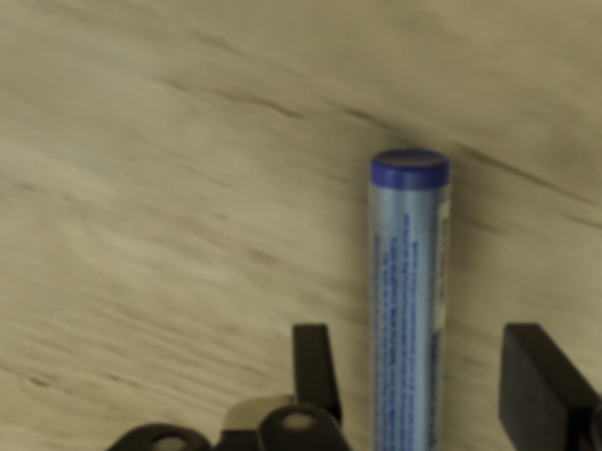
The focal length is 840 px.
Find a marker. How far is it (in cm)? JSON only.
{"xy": [414, 387], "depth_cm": 20.3}
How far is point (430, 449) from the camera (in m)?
0.210
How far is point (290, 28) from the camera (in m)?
0.197
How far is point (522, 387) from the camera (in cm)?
15.3
